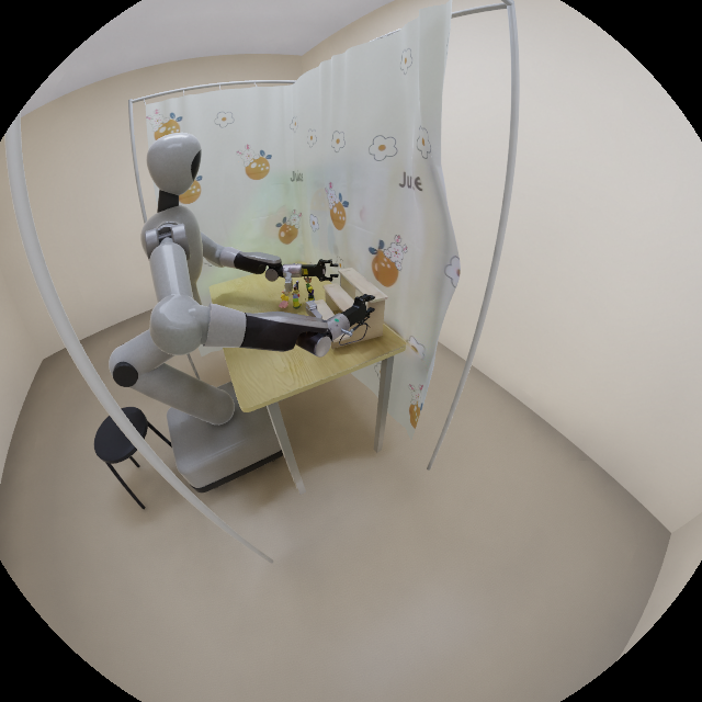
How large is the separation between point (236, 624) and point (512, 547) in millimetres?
1285

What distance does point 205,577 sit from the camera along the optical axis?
857 millimetres

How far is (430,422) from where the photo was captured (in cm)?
160.1

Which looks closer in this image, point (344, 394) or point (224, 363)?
point (344, 394)

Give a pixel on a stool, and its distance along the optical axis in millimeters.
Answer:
[109, 439], 914 millimeters

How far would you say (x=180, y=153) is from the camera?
1.924ft

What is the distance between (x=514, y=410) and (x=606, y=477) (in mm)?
821

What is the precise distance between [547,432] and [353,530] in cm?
134.4

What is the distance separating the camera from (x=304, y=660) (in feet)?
1.985

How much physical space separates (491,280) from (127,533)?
6.485 feet

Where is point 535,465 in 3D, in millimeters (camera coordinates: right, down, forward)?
(1070, 664, 1293)

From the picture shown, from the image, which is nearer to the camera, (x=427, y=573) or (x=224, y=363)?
(x=427, y=573)

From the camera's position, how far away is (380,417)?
4.141 feet

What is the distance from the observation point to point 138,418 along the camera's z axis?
103.0 centimetres

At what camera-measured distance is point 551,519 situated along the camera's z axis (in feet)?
3.345

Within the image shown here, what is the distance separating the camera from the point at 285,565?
959 millimetres

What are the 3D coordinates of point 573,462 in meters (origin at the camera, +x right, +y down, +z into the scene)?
(1.369, 0.686, 1.260)

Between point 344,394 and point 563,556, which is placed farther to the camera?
point 344,394
